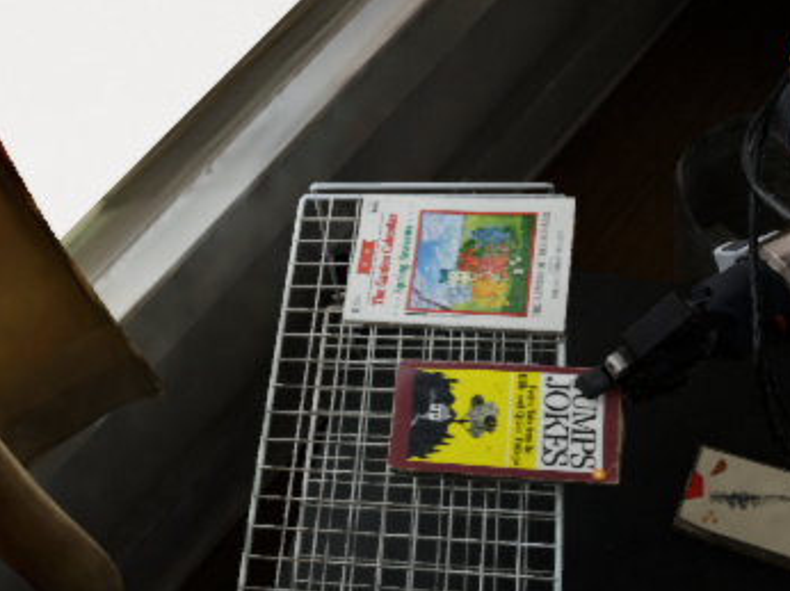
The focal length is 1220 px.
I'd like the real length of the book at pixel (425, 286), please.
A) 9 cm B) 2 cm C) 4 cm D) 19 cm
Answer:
D
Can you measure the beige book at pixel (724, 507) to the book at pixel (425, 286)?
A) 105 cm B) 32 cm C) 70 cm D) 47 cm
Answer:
D
